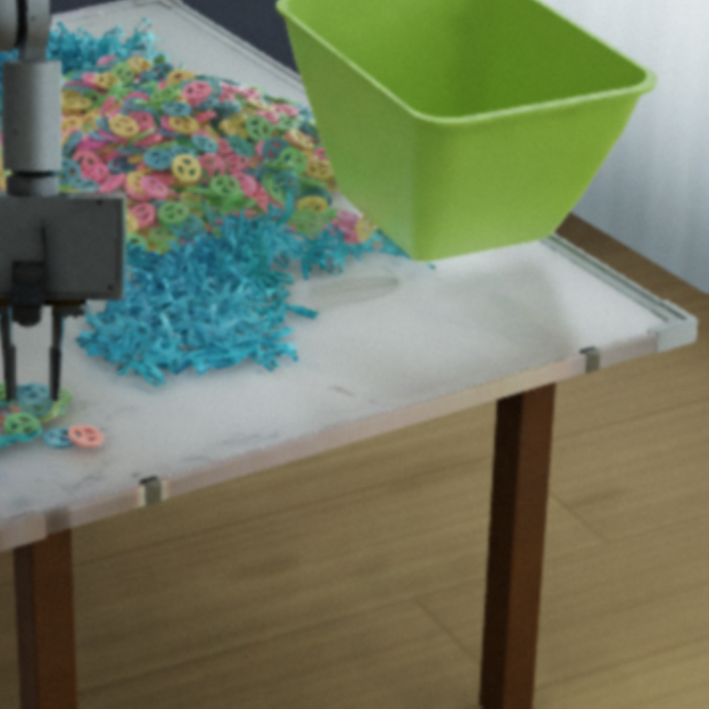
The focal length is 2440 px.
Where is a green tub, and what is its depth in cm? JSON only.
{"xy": [453, 70], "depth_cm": 244.6}
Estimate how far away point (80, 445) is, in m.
2.025
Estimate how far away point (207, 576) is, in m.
2.702
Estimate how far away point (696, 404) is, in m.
3.005
